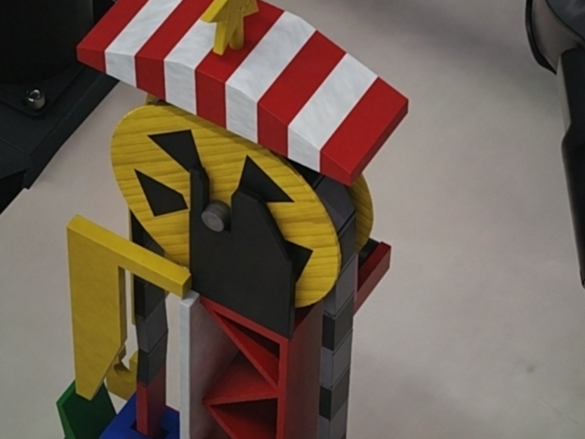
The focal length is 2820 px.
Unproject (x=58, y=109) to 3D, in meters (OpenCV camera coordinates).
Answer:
(-0.107, -0.050, 1.286)

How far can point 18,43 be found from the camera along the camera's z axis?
1266 millimetres

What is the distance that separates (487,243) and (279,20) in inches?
19.05

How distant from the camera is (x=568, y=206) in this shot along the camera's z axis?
4.221 ft

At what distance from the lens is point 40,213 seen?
1.270 meters

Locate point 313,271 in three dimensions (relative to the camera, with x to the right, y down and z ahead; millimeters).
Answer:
(6, 15, 834)

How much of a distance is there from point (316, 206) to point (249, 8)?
0.204 feet

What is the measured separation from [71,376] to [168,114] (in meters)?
0.413

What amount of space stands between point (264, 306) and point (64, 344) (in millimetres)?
383

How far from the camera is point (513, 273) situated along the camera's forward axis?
1261 mm

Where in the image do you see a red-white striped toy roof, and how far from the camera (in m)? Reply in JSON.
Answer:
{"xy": [162, 24], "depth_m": 0.808}

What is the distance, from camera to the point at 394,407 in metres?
1.214

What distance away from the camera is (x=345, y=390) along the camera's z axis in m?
0.895

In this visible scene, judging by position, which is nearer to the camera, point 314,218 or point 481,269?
point 314,218

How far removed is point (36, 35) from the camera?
126.5cm

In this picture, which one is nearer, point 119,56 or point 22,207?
point 119,56

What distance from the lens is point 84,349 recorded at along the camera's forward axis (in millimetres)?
922

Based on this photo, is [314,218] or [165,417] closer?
[314,218]
